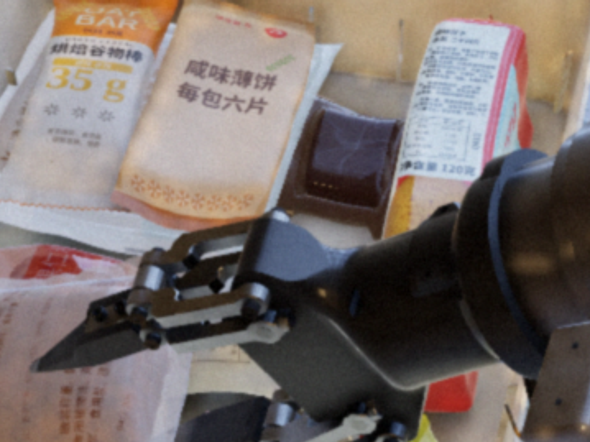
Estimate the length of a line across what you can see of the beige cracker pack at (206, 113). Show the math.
Actual size: about 6.0 cm
Edges: (149, 94), (287, 141)
Apparent size = sqrt((287 - 149)^2 + (141 - 94)^2) = 146 px
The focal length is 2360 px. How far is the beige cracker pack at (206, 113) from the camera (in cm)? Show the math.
Depth = focal length * actual size / apparent size = 2360 * 6.0 / 146 = 97.0 cm
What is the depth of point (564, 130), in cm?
100.6
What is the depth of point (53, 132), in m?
0.94
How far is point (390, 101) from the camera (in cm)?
101.9
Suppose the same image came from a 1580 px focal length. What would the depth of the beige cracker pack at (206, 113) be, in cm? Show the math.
Depth = focal length * actual size / apparent size = 1580 * 6.0 / 146 = 64.9 cm
